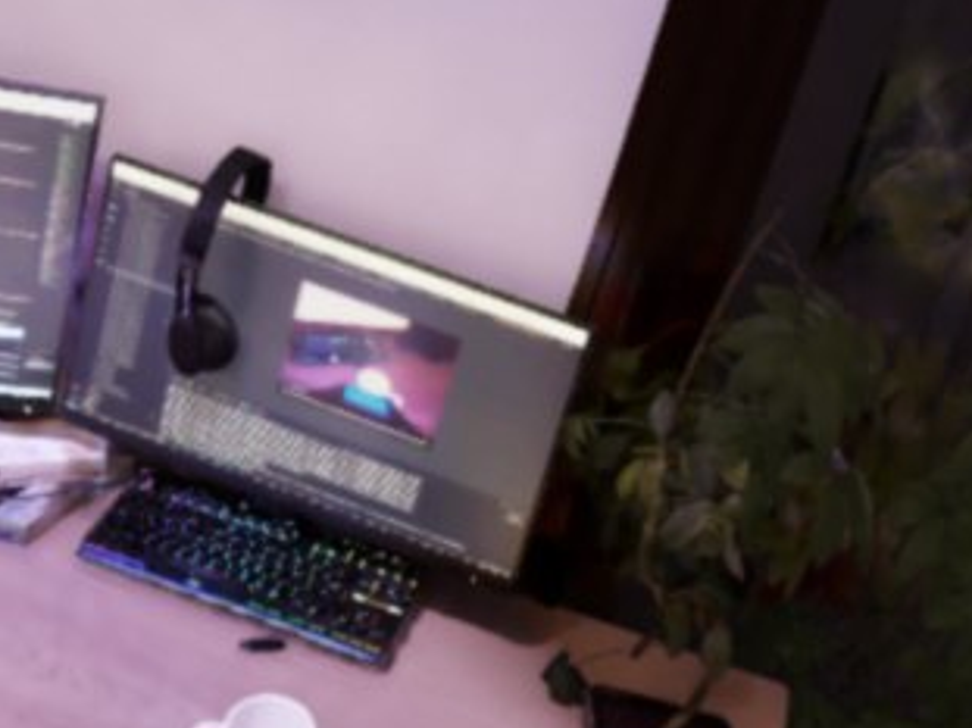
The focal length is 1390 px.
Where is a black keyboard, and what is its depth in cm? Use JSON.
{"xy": [270, 554], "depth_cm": 151.7}
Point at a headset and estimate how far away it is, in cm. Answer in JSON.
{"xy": [195, 335], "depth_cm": 141.7}
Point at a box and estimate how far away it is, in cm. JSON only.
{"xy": [57, 445], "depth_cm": 155.7}
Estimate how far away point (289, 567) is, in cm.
150.8
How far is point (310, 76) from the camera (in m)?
1.458
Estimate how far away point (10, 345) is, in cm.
148.6
